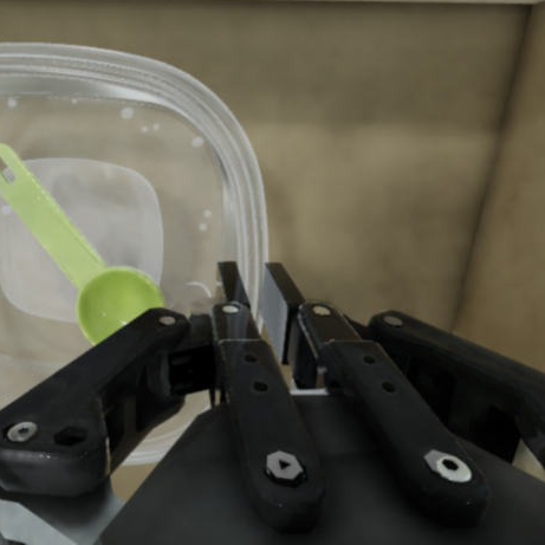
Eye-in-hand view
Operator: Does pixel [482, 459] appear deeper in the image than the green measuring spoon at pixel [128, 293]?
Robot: Nope.
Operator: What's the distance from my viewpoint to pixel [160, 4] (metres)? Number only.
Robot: 0.198
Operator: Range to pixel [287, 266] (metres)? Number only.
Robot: 0.262
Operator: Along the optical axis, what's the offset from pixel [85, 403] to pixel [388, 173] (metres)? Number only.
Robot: 0.164
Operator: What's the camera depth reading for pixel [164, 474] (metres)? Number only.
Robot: 0.075
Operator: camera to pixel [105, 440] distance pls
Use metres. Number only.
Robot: 0.076
